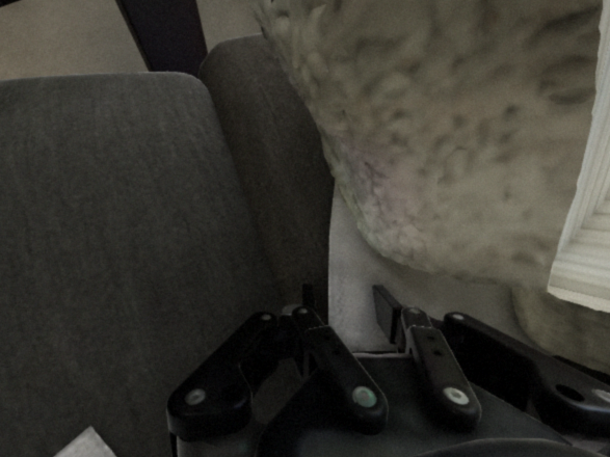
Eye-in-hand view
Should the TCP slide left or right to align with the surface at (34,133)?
left
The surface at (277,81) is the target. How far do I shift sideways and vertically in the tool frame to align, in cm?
4.8 cm left and 17.5 cm up
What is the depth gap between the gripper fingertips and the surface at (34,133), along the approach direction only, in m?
roughly 0.026 m
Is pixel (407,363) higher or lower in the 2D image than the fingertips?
lower
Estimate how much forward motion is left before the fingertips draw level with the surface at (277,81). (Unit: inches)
roughly 3.5 in
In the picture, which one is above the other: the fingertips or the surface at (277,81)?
the surface at (277,81)
